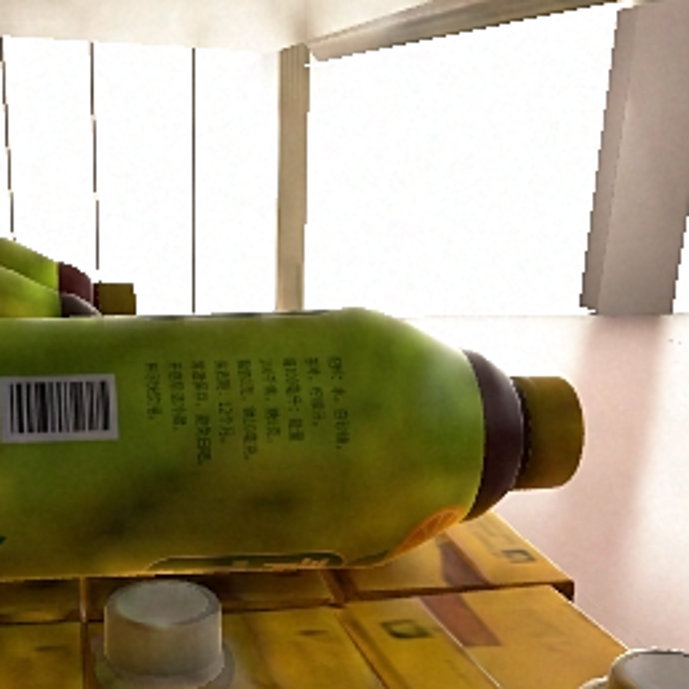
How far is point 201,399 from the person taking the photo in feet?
0.80

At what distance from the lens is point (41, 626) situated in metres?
0.23

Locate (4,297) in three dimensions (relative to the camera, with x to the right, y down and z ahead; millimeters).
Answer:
(-108, -14, 329)

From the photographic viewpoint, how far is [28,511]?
0.760 ft

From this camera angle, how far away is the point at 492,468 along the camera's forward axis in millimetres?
272

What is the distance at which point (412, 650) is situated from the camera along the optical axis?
0.23 m

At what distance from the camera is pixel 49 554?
0.786 ft

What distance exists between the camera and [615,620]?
39.14 inches

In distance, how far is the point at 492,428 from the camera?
0.888 ft

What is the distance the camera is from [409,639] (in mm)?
237
